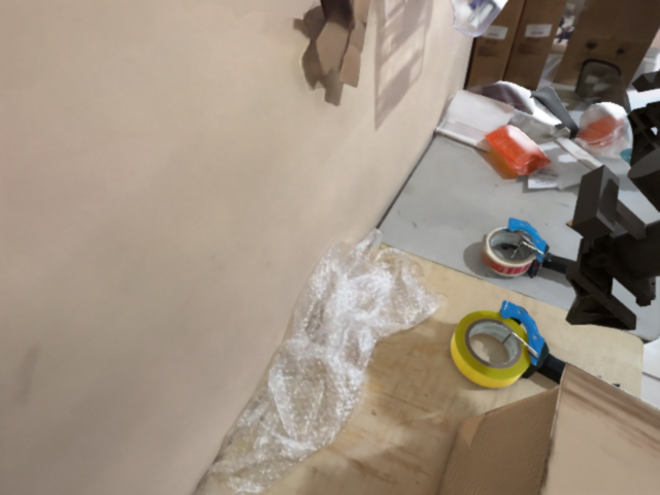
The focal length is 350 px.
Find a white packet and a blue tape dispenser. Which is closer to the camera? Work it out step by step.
White packet: at (471, 124), depth ≈ 103.6 cm
Blue tape dispenser: at (537, 356), depth ≈ 56.3 cm
Comparison: 56.3 < 103.6
Closer: blue tape dispenser
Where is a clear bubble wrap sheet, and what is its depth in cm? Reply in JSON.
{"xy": [317, 367], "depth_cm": 61.2}
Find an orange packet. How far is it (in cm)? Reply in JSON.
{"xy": [531, 158], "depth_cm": 90.1}
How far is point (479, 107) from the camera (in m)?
1.013
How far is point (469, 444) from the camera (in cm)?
47.7
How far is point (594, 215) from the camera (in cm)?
34.5
